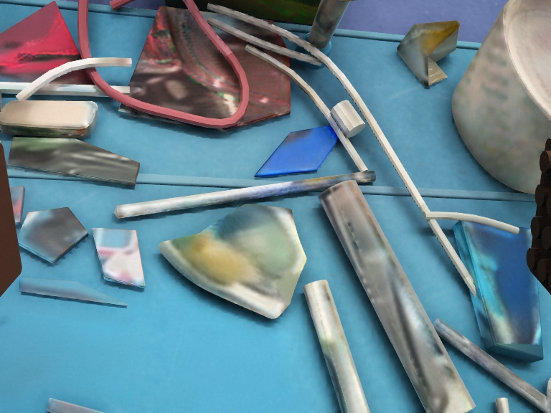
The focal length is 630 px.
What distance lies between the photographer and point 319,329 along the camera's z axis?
0.251 m

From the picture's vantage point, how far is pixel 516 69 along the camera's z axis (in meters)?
0.263

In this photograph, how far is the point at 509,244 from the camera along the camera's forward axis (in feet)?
0.927

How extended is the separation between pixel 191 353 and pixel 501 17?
193 millimetres

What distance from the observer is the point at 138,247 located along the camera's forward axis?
25.4cm

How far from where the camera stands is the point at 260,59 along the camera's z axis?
0.302 metres

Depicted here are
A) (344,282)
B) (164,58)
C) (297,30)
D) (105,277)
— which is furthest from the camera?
(297,30)

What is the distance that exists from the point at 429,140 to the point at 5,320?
0.205 meters

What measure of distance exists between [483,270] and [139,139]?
161 millimetres

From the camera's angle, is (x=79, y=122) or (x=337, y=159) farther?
(x=337, y=159)

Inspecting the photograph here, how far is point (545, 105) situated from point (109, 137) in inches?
7.36

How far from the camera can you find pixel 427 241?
0.941ft

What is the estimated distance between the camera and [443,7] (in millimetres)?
354

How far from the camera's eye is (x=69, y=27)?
0.959 feet

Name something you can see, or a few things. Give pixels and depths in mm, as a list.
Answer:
- flat blue shard (318,146): 292 mm
- thin straight rod (239,192): 271 mm
- blue slab (498,268): 277 mm
- dark angular shard (98,160): 265 mm
- tube (423,343): 247 mm

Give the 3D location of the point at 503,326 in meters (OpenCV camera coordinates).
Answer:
(0.096, 0.051, 0.266)

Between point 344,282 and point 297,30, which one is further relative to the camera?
point 297,30

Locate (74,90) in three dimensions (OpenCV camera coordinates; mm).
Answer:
(-87, -50, 274)
